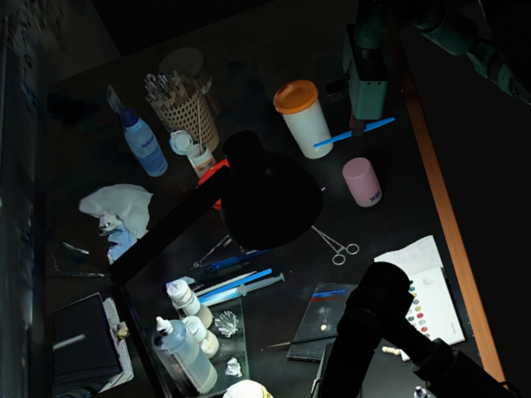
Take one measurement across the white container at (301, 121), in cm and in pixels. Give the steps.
True size ≈ 6.3 cm
Edges: (288, 128), (322, 111)
Size in pixels = √((322 − 288)² + (128 − 111)²) = 38 px
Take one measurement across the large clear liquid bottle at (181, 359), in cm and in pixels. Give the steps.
True size ≈ 6.0 cm
Edges: (166, 369), (201, 348)
Size in pixels = √((201 − 166)² + (369 − 348)²) = 41 px
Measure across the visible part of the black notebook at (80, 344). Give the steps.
True size ≈ 12.0 cm
Edges: (53, 344), (125, 344)
Size in pixels = 125 − 53 = 72 px
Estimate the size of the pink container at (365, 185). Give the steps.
True size ≈ 8.2 cm
Edges: (352, 159), (372, 205)
Size in pixels = √((372 − 352)² + (205 − 159)²) = 50 px
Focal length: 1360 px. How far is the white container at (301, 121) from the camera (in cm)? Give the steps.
Depth = focal length × true size / size in pixels = 1360 × 6.3 / 38 = 225.5 cm
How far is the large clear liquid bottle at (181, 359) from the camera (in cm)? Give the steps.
Depth = focal length × true size / size in pixels = 1360 × 6.0 / 41 = 199.0 cm
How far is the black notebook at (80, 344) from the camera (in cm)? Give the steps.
Depth = focal length × true size / size in pixels = 1360 × 12.0 / 72 = 226.7 cm
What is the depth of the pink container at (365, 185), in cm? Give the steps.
Depth = focal length × true size / size in pixels = 1360 × 8.2 / 50 = 223.0 cm
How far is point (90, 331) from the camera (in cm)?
217.7
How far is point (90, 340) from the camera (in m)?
2.164
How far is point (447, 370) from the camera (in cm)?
154.5
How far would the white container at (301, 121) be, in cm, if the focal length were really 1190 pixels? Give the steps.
Depth = focal length × true size / size in pixels = 1190 × 6.3 / 38 = 197.3 cm
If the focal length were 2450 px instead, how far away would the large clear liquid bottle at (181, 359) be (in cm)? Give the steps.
Depth = focal length × true size / size in pixels = 2450 × 6.0 / 41 = 358.5 cm
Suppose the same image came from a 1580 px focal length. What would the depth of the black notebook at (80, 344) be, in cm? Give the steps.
Depth = focal length × true size / size in pixels = 1580 × 12.0 / 72 = 263.3 cm
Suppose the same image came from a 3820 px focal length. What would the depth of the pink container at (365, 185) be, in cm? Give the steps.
Depth = focal length × true size / size in pixels = 3820 × 8.2 / 50 = 626.5 cm
